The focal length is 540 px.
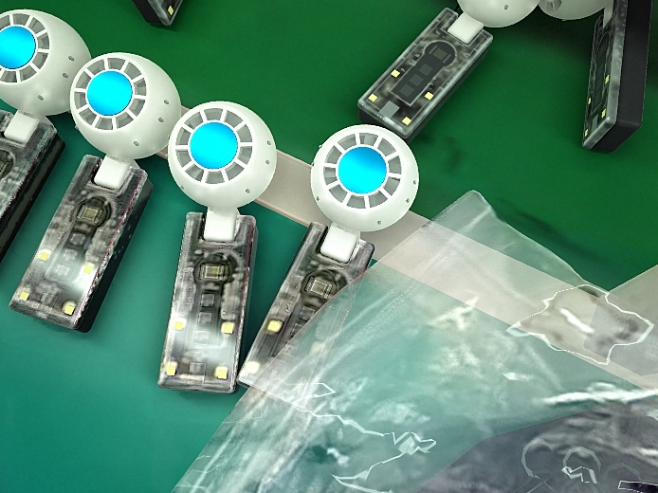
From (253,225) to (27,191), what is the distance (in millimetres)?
151

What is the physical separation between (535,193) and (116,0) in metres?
0.35

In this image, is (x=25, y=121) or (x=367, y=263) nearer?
(x=367, y=263)

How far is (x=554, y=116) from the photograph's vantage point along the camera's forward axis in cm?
39.2

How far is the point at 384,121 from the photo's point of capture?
0.37m

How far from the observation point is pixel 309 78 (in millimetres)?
406

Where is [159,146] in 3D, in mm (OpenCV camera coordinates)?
(-107, -63, 344)

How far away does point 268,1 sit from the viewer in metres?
0.43

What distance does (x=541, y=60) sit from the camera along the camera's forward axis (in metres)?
0.41

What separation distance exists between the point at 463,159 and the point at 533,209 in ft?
0.19

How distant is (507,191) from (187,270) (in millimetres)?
219

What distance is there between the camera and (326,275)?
1.053 feet

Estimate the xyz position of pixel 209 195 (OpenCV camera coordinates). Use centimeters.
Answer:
(-6.9, -2.9, 31.4)

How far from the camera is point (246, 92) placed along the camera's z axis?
0.40 meters

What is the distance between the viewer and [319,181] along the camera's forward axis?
307mm

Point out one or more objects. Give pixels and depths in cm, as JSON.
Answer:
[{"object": "electronic gadget", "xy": [618, 77], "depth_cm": 34.8}]

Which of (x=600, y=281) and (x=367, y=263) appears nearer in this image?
(x=367, y=263)

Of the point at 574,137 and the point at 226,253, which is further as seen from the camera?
the point at 574,137
